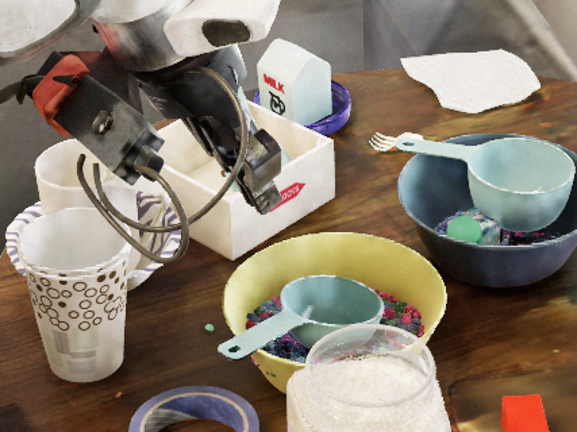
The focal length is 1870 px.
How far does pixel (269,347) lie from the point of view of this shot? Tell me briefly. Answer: About 1.5 m from the camera.
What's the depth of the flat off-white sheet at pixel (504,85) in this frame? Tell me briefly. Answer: 1.8 m or so.
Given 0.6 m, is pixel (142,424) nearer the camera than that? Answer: No.
